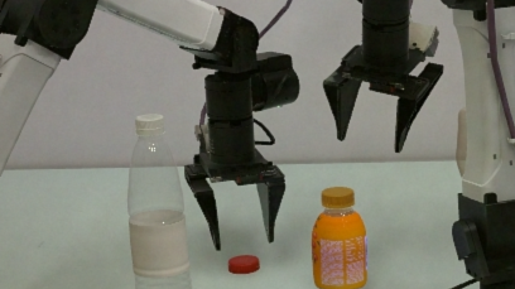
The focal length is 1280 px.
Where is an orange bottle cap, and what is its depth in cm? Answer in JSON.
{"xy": [337, 193], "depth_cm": 150.3}
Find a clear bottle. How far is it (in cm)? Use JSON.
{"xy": [155, 201], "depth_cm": 143.8}
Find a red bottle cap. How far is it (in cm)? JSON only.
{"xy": [237, 263], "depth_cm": 160.2}
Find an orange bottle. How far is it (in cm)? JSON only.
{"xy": [338, 268], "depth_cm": 149.9}
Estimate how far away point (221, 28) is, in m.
1.540
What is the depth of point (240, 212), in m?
1.854
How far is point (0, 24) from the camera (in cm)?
138.8
